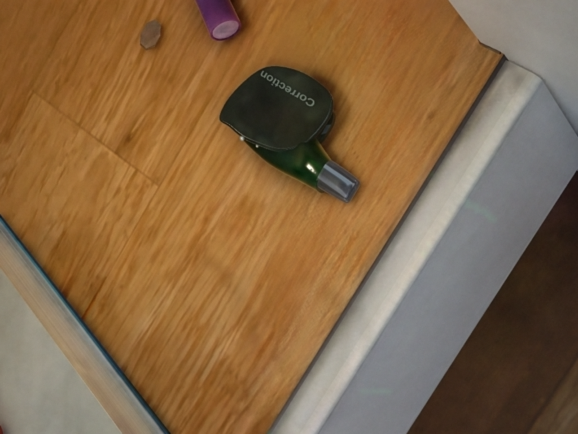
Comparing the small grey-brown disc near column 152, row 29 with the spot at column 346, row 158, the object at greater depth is the small grey-brown disc near column 152, row 29.
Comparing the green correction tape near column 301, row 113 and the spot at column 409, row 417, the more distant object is the spot at column 409, row 417.
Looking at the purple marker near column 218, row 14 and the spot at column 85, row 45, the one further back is the spot at column 85, row 45.
